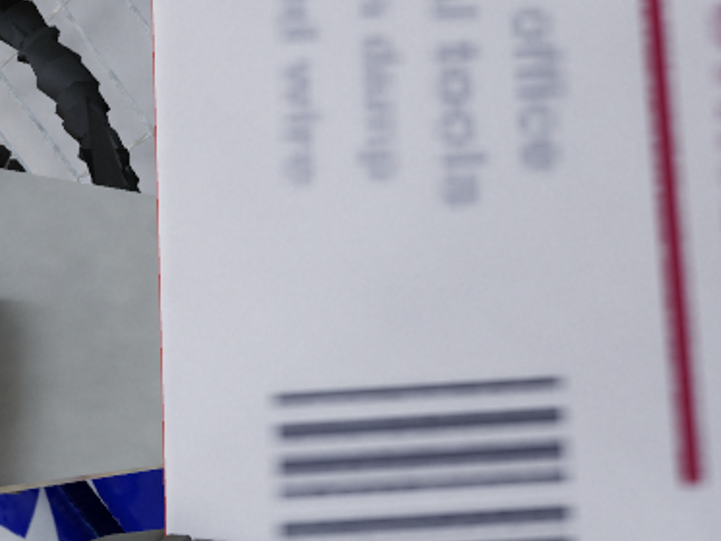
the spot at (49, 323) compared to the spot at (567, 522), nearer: spot at (567, 522)
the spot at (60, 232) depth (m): 0.210
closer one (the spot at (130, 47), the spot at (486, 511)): spot at (486, 511)
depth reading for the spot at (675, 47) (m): 0.075
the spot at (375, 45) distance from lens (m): 0.076
